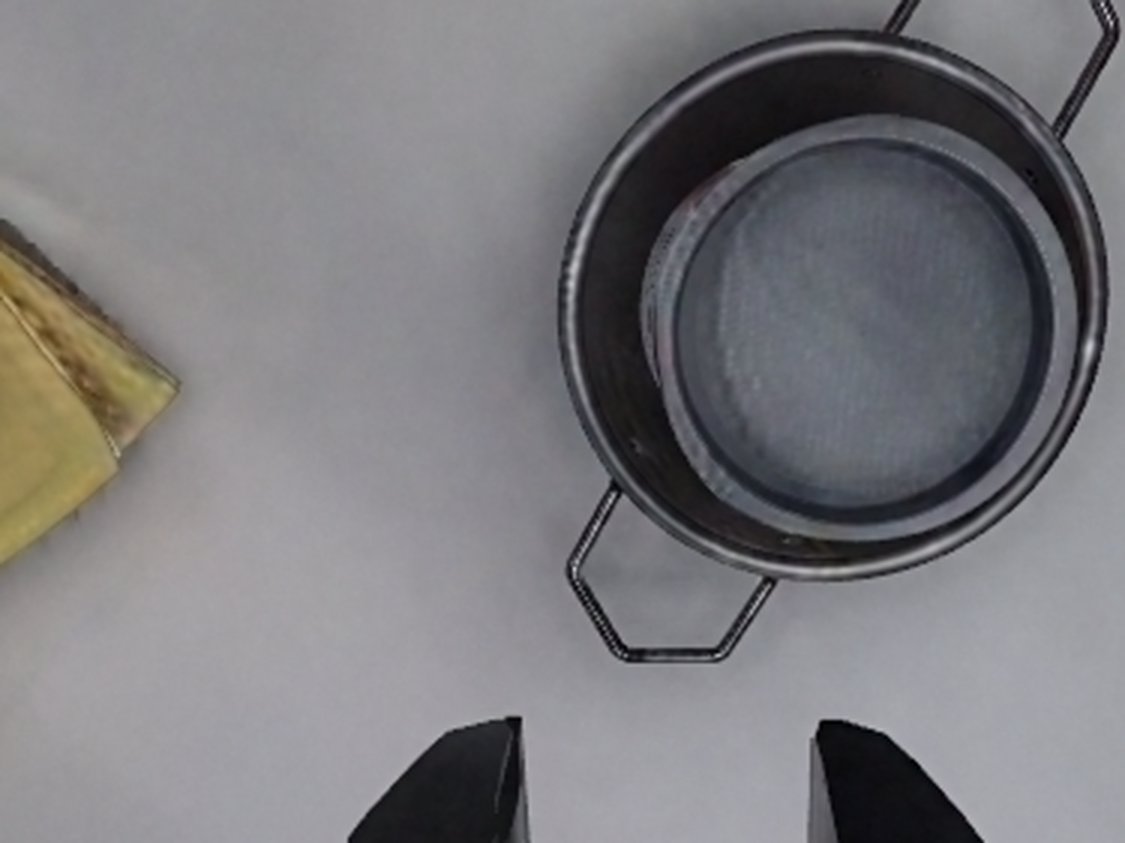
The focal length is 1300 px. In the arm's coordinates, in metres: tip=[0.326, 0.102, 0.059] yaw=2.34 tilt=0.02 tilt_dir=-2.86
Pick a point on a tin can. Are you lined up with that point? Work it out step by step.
Tin can: at (778, 355)
Going straight down, the gripper lands at: (661, 582)
Gap right in the image ≈ 0.018 m
Gap up in the image ≈ 0.055 m
Image right, in the arm's axes = (cos(yaw), sin(yaw)) = (cos(2.34), sin(2.34)) = (-0.696, 0.718)
Image up, in the arm's axes = (-sin(yaw), cos(yaw)) = (-0.718, -0.696)
Move = gap right × image right + gap up × image up = 0.018 × (-0.696, 0.718) + 0.055 × (-0.718, -0.696) = (-0.052, -0.025) m
New position = tip + move = (0.326, 0.102) + (-0.052, -0.025) = (0.274, 0.077) m
Length of the move = √((-0.052)² + (-0.025)²) = 0.058 m
Lined up (within 0.02 m)? 0.058 ≥ 0.02, so no
